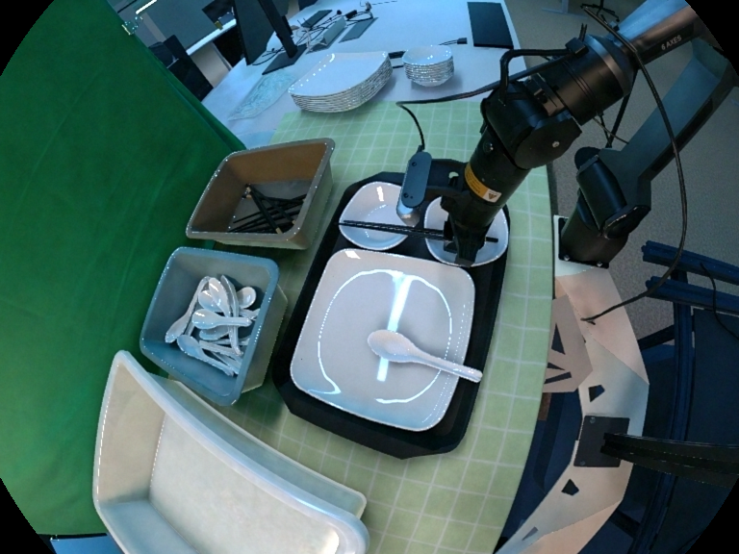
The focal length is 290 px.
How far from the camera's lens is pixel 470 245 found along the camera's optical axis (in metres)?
0.31

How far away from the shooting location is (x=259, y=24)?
0.95 meters

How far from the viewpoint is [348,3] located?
1.27 m

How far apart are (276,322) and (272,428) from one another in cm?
17.6

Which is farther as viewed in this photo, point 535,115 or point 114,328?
point 114,328

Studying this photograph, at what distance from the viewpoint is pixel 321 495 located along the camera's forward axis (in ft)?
0.92

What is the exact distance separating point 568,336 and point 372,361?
28.7 centimetres

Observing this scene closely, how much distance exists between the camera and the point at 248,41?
1.01 meters

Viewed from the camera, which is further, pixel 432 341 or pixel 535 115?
pixel 432 341

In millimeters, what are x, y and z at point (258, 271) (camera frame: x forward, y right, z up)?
(436, -176, 8)

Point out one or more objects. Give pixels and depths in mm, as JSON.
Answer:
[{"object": "brown bin", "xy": [258, 170], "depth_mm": 599}, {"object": "black chopstick", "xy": [416, 235], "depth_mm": 422}, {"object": "white square plate", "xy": [443, 331], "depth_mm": 385}]

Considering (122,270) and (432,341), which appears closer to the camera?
(432,341)

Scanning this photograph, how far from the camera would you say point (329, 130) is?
2.135ft

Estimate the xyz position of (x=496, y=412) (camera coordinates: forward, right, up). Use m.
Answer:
(0.332, 0.169, -0.180)

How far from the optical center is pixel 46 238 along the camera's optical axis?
25.5cm

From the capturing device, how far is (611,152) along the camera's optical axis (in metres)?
0.24

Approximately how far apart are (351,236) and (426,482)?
38.9 cm

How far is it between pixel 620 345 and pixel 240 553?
72.3cm
